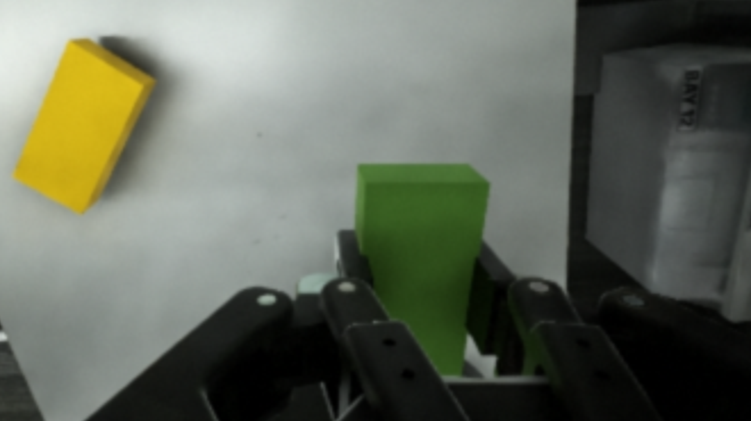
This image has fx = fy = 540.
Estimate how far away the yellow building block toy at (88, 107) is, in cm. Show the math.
Real size ~ 6.6 cm
Edges: (46, 195), (115, 54)
Size in the image = sqrt((115 - 46)**2 + (195 - 54)**2) = 157 px
Distance from the camera = focal length * real size / size in the image = 540 * 6.6 / 157 = 22.7 cm
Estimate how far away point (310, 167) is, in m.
0.252
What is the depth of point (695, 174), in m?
0.827
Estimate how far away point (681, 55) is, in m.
0.855
